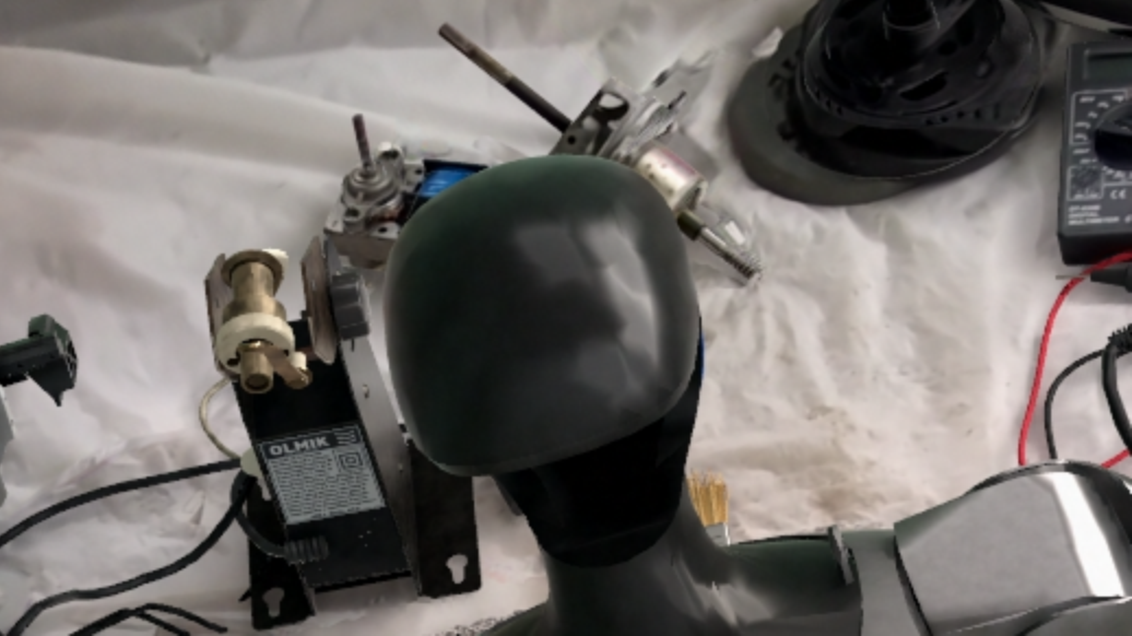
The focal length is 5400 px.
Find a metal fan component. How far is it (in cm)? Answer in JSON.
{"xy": [626, 119], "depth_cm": 266.3}
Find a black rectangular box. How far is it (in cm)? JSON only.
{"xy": [326, 374], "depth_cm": 251.6}
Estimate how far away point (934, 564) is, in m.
1.976
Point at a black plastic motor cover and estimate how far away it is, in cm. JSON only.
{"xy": [864, 44], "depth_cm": 271.2}
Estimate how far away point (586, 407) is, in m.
1.852
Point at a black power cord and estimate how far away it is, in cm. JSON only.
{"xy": [36, 606], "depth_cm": 246.7}
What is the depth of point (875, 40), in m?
2.713
